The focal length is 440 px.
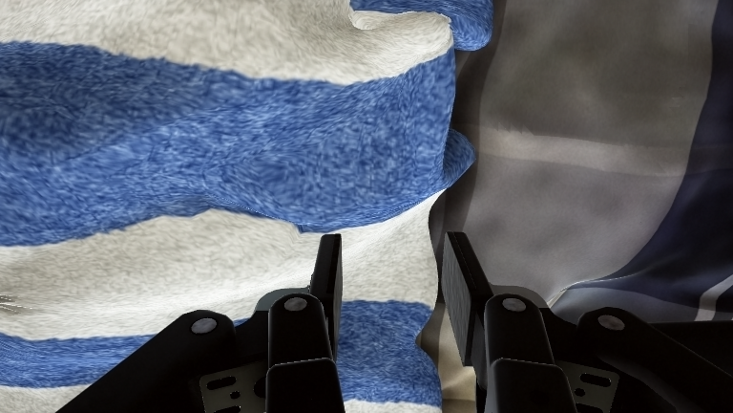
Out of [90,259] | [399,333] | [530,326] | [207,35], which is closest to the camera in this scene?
[530,326]

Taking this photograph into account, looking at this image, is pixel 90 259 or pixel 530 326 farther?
pixel 90 259

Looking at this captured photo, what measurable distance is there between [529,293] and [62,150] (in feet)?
0.446

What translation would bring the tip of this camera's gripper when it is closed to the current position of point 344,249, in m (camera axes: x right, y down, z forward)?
(-0.017, -0.001, 0.019)

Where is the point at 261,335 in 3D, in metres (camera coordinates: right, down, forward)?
(-0.023, 0.028, 0.097)

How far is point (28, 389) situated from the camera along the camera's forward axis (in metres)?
0.169

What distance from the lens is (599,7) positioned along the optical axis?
14.8cm

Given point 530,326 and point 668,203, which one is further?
point 668,203

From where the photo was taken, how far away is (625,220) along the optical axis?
165mm

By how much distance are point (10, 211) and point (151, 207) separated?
41 mm

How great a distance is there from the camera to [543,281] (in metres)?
0.184

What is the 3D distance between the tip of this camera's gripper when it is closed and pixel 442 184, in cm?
3.3

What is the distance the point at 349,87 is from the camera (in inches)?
5.27

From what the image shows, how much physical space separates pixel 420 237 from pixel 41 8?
0.453 feet

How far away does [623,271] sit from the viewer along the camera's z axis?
0.603ft

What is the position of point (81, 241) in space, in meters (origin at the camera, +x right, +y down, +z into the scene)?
(-0.093, 0.011, 0.143)

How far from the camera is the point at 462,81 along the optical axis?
0.160m

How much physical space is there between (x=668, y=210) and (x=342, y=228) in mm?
122

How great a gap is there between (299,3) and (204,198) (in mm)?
67

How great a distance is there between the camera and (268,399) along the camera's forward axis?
6.8cm

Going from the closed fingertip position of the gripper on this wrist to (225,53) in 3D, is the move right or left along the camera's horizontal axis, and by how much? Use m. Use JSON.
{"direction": "left", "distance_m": 0.049}

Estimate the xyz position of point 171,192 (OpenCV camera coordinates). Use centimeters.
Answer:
(-6.3, -0.4, 14.1)

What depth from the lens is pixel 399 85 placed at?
0.448ft

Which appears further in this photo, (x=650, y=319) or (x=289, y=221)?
(x=650, y=319)

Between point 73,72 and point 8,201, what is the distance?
0.046m

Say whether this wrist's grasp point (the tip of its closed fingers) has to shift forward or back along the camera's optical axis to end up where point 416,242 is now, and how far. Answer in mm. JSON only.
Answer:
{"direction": "forward", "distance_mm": 31}

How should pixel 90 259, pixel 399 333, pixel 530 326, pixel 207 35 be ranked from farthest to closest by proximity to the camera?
pixel 399 333 → pixel 90 259 → pixel 207 35 → pixel 530 326
